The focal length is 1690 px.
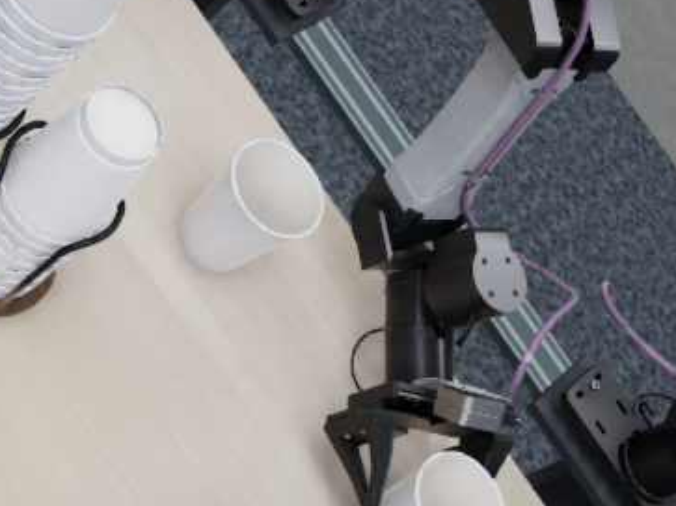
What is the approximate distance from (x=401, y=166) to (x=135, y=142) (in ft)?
1.036

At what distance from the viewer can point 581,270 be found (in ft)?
9.292

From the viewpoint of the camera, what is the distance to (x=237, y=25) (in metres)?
2.593

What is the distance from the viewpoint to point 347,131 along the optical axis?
8.665ft

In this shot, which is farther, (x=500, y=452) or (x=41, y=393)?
(x=500, y=452)

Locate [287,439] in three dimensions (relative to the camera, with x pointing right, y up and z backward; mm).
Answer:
(-42, -154, -1402)

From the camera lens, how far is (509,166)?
283.2 centimetres

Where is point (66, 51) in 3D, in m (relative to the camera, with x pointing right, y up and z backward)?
(-0.177, 0.132, -1.088)

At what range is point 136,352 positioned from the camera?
1346mm

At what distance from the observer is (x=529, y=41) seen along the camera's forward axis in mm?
1265

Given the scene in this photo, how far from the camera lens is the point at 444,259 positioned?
138.0 cm

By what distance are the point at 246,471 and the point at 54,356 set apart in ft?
0.609

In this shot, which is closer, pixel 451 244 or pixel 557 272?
pixel 451 244

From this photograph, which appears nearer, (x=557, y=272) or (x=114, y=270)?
(x=114, y=270)

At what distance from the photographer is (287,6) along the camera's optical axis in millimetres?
1566

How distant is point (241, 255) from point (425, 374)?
0.176 m

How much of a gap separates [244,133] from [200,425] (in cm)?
29.3

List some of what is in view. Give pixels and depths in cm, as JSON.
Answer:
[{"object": "white paper cup", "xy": [211, 229], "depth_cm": 137.0}]
